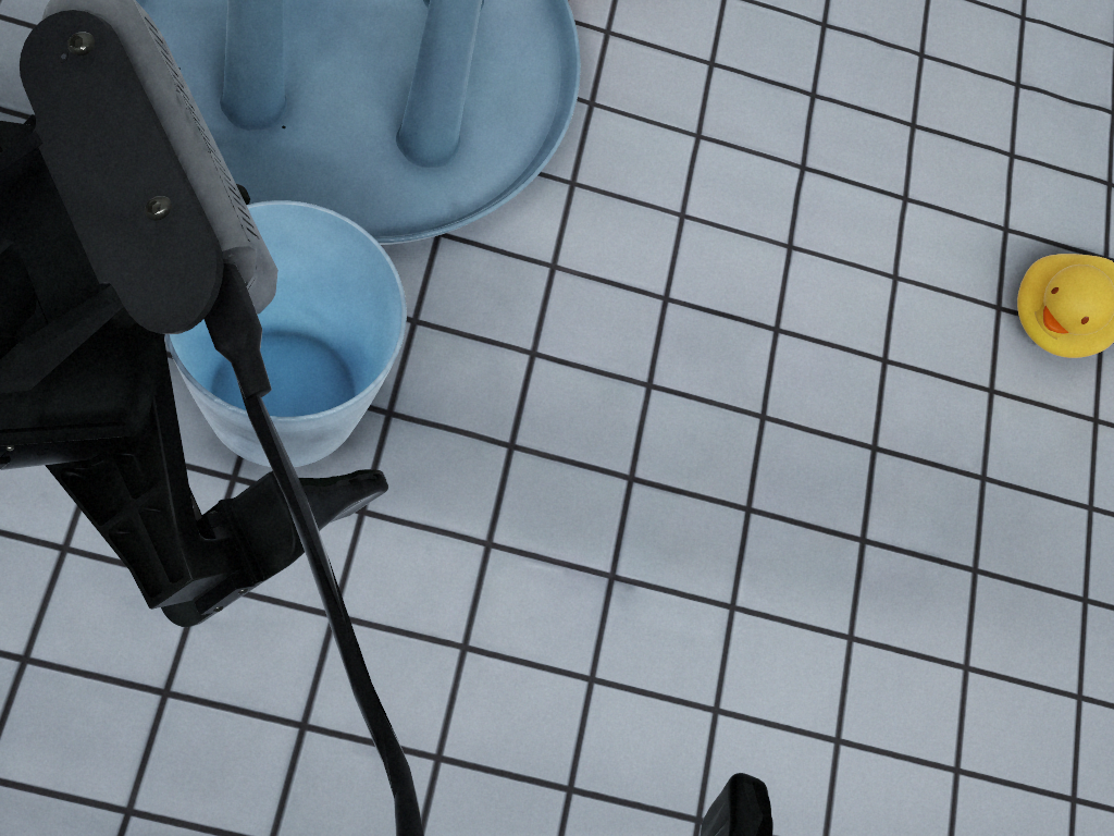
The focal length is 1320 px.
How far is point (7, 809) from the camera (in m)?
0.426
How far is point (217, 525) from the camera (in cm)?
35.5
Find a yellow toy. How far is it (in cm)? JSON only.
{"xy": [1081, 284], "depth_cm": 52.8}
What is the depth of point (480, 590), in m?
0.480
